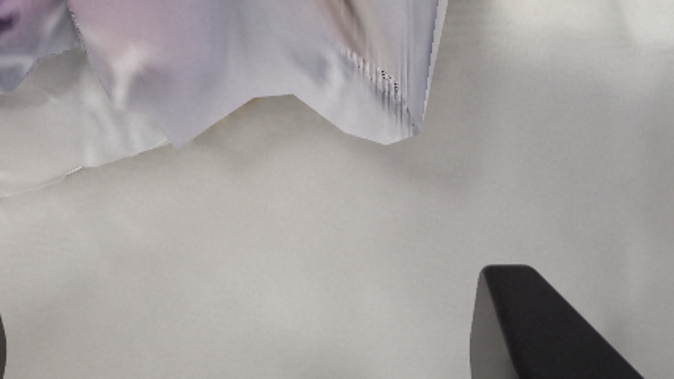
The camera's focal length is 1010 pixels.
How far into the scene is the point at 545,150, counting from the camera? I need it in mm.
Seen from the camera, the point at 545,150 lies at a depth of 178 mm.
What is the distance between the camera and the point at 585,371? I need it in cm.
The camera is separated from the point at 585,371 by 6.8 cm.
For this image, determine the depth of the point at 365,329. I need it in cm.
The point at 365,329 appears at a camera distance of 18.3 cm.
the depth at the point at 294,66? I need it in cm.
The point at 294,66 has a depth from the camera of 14.7 cm.
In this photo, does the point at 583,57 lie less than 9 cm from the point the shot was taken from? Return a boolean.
False
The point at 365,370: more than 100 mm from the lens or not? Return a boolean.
True
